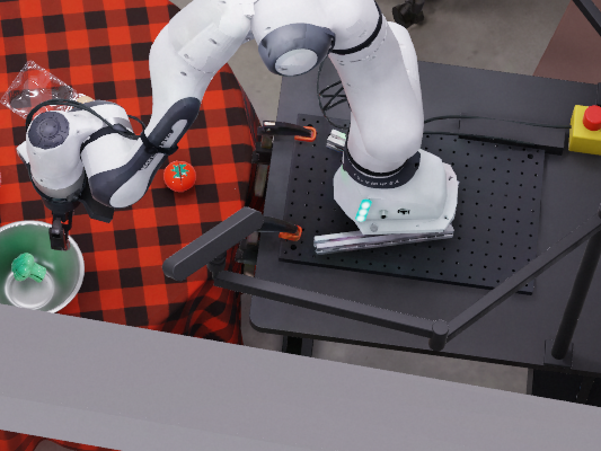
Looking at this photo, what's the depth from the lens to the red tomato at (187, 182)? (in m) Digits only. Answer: 4.73
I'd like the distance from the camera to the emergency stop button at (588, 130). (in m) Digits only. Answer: 4.71
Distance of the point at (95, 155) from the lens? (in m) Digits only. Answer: 4.19
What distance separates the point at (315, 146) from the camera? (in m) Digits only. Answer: 4.71
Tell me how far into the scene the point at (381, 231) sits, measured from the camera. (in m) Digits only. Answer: 4.56
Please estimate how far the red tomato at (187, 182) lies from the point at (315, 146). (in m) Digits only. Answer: 0.24
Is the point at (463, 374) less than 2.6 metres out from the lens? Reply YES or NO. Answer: NO.
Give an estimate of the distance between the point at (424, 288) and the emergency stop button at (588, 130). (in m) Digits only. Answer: 0.43
